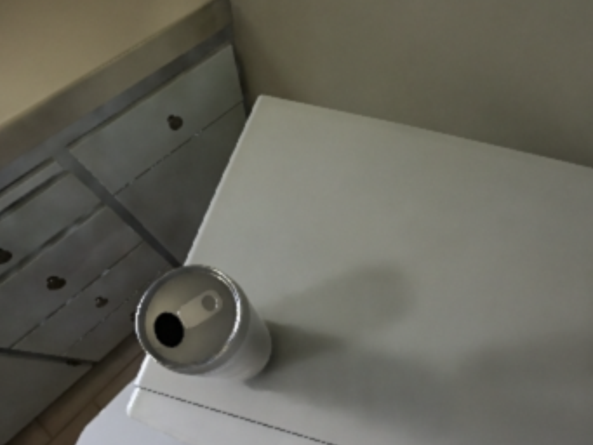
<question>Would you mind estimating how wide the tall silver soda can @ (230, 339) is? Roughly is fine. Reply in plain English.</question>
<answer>Roughly 2 inches.</answer>
